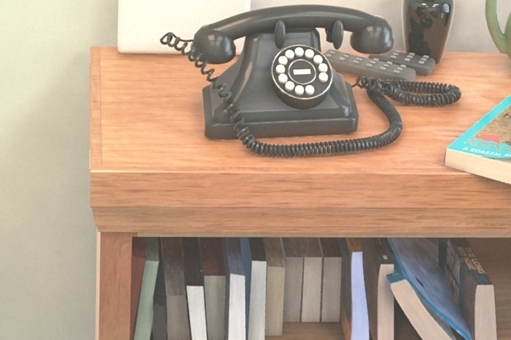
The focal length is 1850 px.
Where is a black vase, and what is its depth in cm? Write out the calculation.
Position in the image: (418, 7)
Edge pixels: (402, 3), (453, 13)
Apparent size = sqrt((453 - 402)^2 + (13 - 3)^2) = 52 px
Physical size ≈ 7.1 cm
Distance from the camera = focal length * physical size / apparent size = 1850 * 7.1 / 52 = 252.6 cm
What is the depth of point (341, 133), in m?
2.320
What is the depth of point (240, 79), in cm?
230.1
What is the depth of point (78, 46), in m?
2.593
